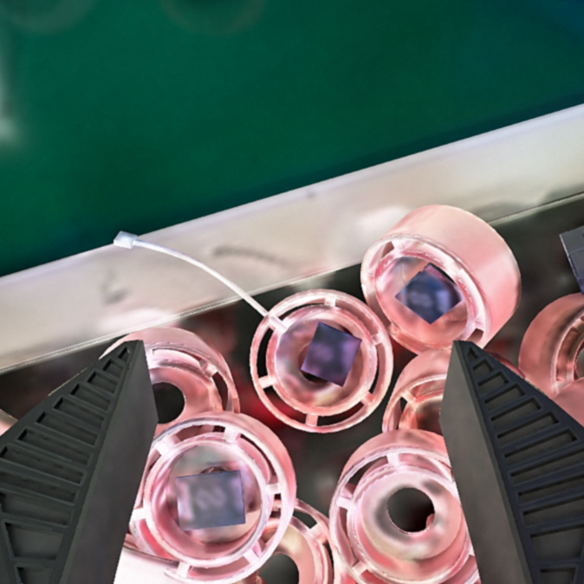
the pink short cylinder @ [332, 357] or the point at [99, 458] nearer to camera
the point at [99, 458]
I'm checking: the point at [142, 362] further than 10 in from the camera?
nope
Tell me the distance from the viewpoint to the point at [524, 581]. No need to be exact.
4 in
How far does the camera sit from the point at [210, 552]? No need to be exact.
8 in
How far from the camera would you say the point at [197, 411] is? No need to be exact.
10 in
